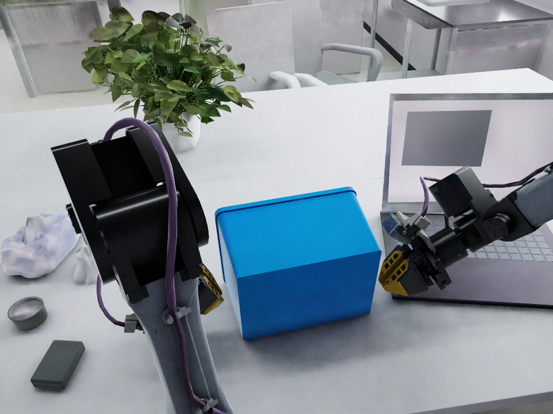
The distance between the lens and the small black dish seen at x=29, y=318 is 0.77 metres.
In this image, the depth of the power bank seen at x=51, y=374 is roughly 0.69 metres.
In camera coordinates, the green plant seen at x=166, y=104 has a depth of 1.12 metres.
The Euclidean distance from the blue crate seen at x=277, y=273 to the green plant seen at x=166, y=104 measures 0.63 metres.
